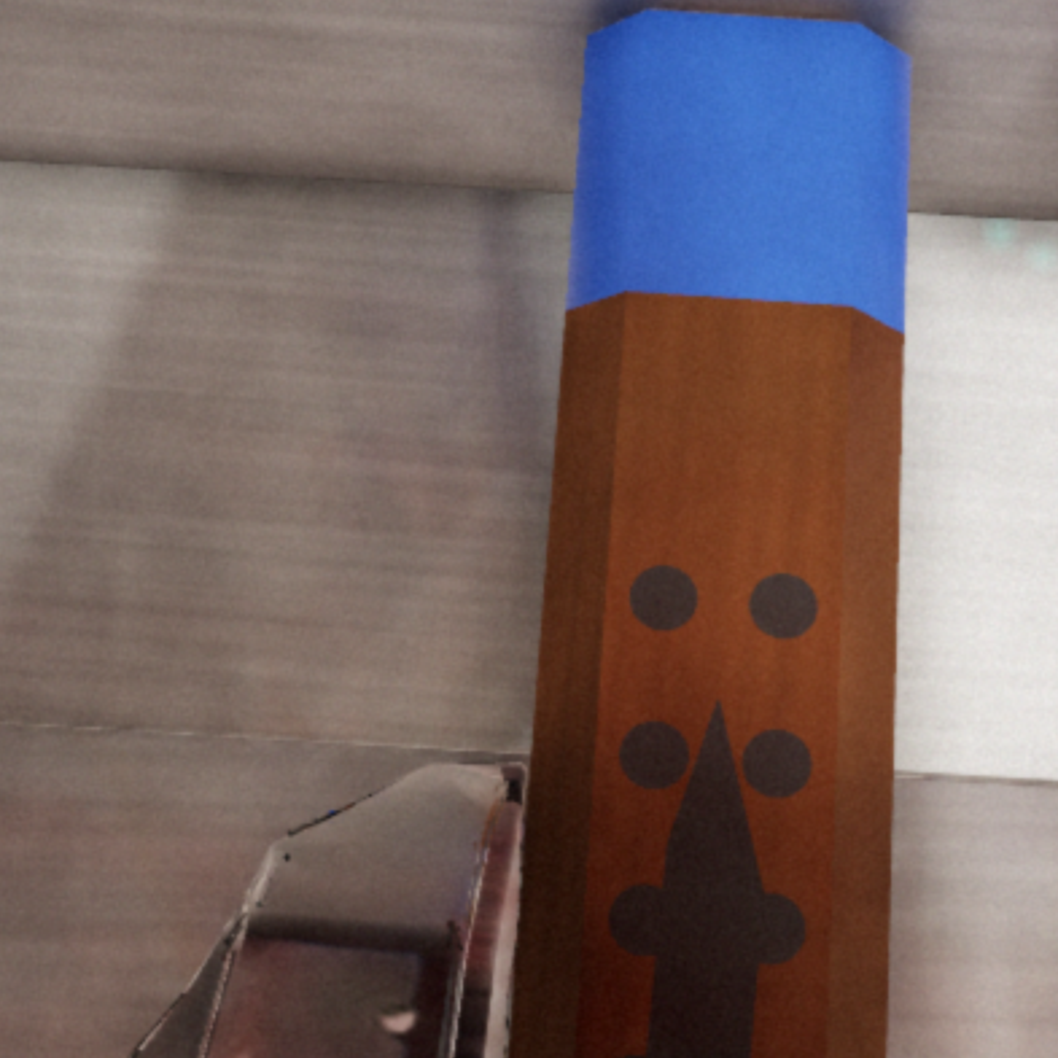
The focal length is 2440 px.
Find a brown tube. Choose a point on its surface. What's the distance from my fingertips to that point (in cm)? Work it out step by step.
Where the fingertips would meet: at (826, 803), depth ~ 10.8 cm
Brown tube: at (752, 542), depth ~ 11.5 cm
Ahead = object depth - fingertip depth = 11.5 - 10.8 = 0.7 cm
Right of the fingertips ~ -0.3 cm
Down from the fingertips ~ -1.1 cm
Distance = sqrt(ahead**2 + right**2 + down**2) = sqrt(0.7**2 + (-0.3)**2 + (-1.1)**2) = 1.3 cm
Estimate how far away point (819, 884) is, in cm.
11.0
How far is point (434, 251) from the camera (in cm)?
14.7
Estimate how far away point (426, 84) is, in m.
0.136
